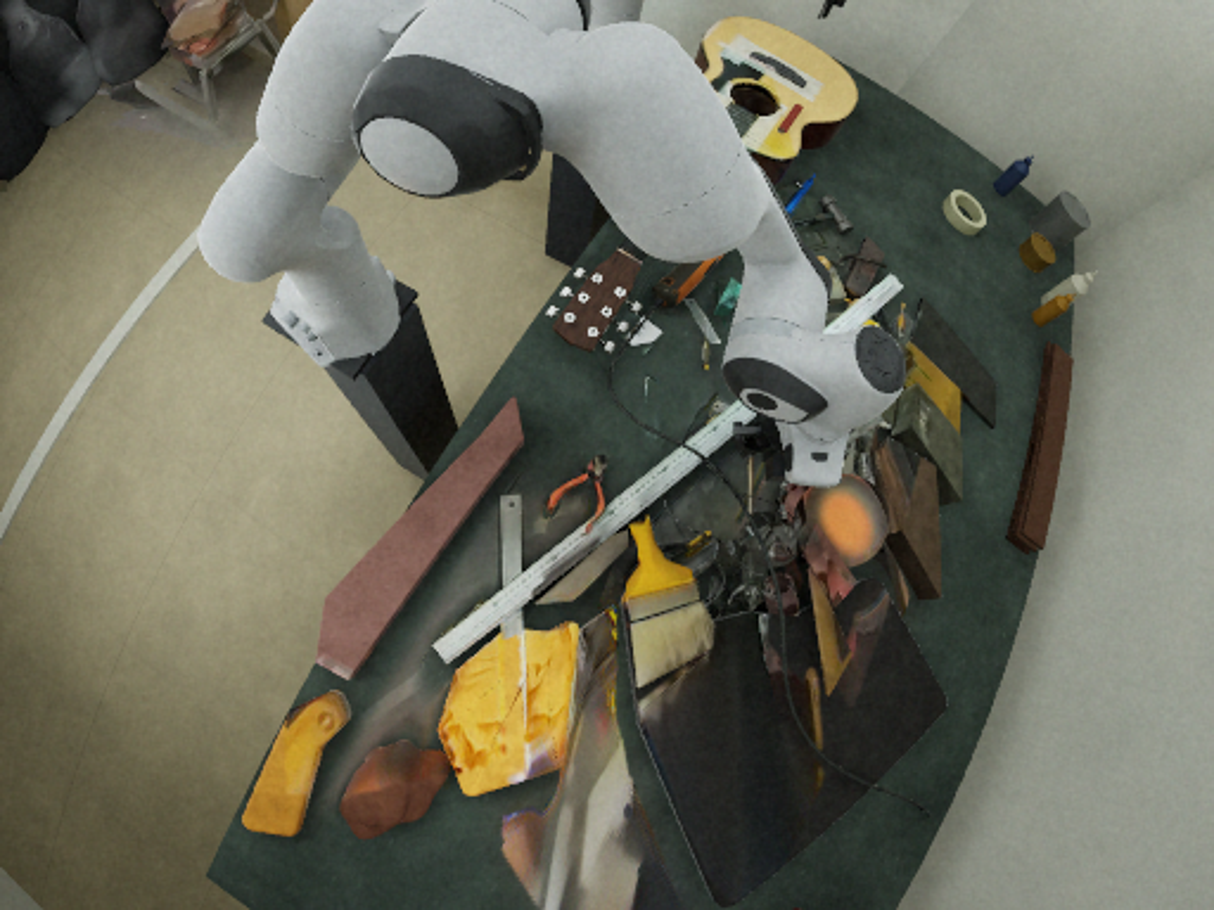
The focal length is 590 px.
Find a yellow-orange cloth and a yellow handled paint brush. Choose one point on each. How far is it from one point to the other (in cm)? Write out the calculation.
Yellow-orange cloth: pixel (487, 707), depth: about 71.6 cm
Yellow handled paint brush: pixel (667, 650), depth: about 72.2 cm
Offset in the image plane: about 24.7 cm
Depth offset = 72.2 - 71.6 = 0.6 cm
Total distance = sqrt(offset in the image plane^2 + depth offset^2) = sqrt(24.7^2 + 0.6^2) = 24.7 cm
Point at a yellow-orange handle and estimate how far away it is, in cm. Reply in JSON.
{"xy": [295, 783], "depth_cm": 63.4}
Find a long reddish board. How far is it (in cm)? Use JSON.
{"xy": [430, 515], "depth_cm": 76.3}
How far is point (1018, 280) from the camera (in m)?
1.084
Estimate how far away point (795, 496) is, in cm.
82.0
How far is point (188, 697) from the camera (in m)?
1.359
